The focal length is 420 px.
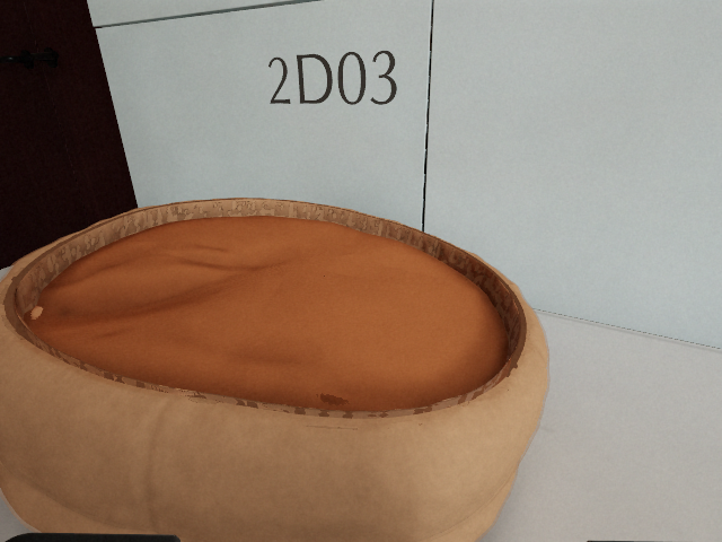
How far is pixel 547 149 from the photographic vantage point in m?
0.277

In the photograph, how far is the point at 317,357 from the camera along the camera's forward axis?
14.0 cm

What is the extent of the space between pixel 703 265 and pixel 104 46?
0.572m

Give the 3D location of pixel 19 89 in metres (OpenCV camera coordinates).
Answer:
(-1.134, -0.602, 1.395)

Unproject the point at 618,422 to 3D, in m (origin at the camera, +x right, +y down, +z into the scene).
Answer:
(0.129, 0.076, 0.209)

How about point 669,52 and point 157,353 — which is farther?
point 669,52

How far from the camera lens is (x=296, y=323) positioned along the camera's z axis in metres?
0.152

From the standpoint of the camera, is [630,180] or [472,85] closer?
[630,180]

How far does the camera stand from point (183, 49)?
15.62 inches

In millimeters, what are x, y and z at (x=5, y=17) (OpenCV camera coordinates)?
(-1093, -777, 1289)

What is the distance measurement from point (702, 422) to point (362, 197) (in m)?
0.265

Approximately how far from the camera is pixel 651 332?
0.287 m

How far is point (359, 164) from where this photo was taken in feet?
1.147

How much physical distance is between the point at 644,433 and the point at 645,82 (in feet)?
0.626

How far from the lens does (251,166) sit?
409 millimetres

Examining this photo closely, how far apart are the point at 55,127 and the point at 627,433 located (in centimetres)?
171.2

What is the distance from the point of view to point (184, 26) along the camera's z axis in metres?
0.386

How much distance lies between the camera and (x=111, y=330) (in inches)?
5.66

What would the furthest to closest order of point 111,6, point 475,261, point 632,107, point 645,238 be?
1. point 111,6
2. point 645,238
3. point 632,107
4. point 475,261

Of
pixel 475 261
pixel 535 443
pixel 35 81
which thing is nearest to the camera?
pixel 535 443

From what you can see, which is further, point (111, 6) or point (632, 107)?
point (111, 6)

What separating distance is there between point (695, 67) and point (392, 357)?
236mm

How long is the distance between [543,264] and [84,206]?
5.306 feet
